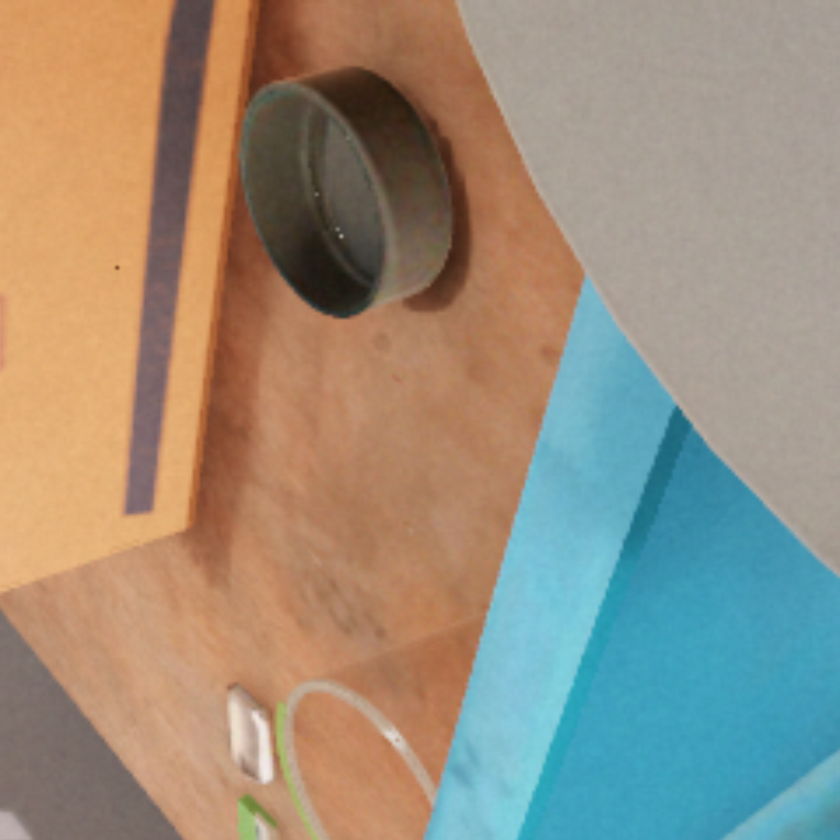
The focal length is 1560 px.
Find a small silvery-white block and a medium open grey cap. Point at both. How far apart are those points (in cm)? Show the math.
Small silvery-white block: at (257, 761), depth ~ 93.6 cm
Medium open grey cap: at (330, 232), depth ~ 66.5 cm
Difference in the image plane ~ 28.7 cm
Depth difference = 93.6 - 66.5 = 27.1 cm
Distance = sqrt(difference in the image plane**2 + depth difference**2) = sqrt(28.7**2 + 27.1**2) = 39.5 cm
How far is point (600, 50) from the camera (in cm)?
8.8
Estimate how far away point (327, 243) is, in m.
0.66
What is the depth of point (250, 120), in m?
0.62
